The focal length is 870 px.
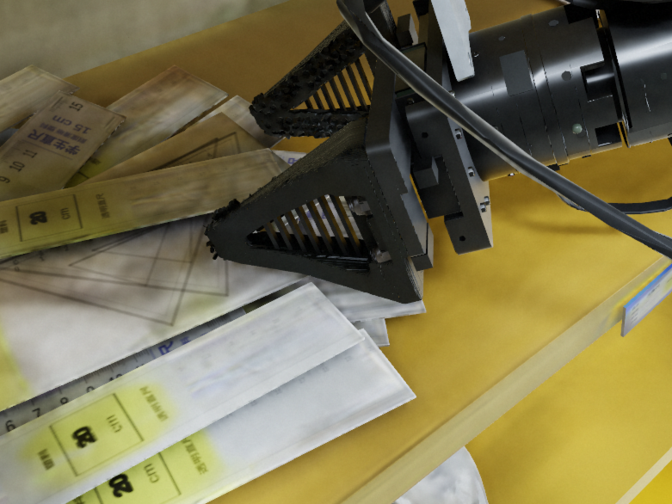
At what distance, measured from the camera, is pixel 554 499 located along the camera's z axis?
62.1cm

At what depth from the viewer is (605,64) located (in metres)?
0.30

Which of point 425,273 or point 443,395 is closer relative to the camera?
point 443,395

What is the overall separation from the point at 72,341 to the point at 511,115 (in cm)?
18.0

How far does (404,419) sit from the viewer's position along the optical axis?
32.6 centimetres

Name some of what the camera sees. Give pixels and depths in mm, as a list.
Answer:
- long ruler packet (243, 177): 382 mm

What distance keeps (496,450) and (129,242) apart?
1.269 feet

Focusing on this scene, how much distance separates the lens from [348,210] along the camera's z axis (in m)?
0.41

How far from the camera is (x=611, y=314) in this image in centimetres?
38.9

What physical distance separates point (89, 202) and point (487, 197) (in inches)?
6.52

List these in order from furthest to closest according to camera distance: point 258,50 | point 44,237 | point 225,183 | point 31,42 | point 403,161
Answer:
point 258,50 > point 31,42 > point 225,183 > point 44,237 > point 403,161

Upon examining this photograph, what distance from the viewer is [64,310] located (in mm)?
335

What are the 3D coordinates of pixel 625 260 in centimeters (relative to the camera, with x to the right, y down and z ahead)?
(13.2, 0.4, 39.4)

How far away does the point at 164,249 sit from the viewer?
1.176 ft

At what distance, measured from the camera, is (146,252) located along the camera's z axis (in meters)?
0.36

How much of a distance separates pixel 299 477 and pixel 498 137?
0.14m

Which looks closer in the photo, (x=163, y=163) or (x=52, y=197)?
(x=52, y=197)

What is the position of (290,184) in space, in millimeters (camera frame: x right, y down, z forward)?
(-15, -23, 296)
